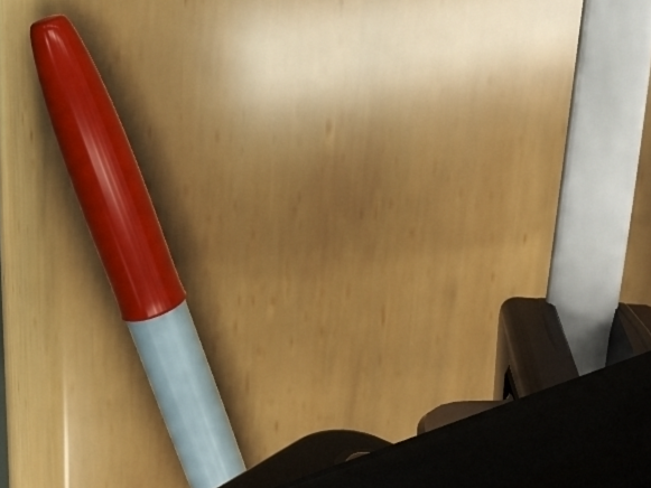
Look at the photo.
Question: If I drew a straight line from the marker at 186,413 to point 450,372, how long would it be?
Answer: 2.0 in

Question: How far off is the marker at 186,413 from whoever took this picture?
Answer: 8.7 in

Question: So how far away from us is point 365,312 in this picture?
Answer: 8.9 in

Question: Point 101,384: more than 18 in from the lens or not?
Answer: no

